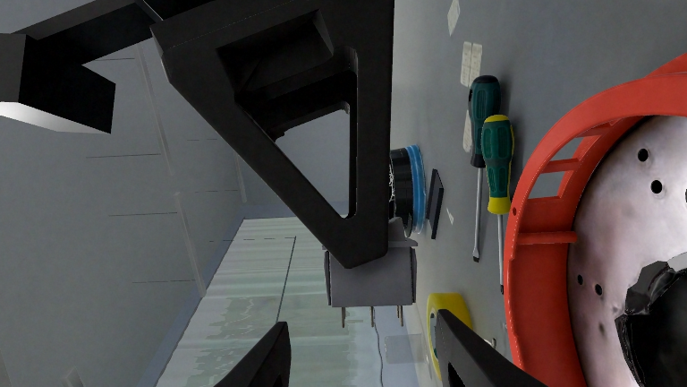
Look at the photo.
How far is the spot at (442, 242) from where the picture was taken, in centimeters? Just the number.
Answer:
71.2
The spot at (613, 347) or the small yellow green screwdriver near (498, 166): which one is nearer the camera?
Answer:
spot at (613, 347)
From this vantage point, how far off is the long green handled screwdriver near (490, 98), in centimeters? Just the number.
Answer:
39.6
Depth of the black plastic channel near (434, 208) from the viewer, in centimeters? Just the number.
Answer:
75.7
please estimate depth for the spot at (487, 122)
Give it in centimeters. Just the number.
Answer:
37.9
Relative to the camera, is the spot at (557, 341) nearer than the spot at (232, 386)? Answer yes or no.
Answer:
No
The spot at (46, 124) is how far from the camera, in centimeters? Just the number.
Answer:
14.1
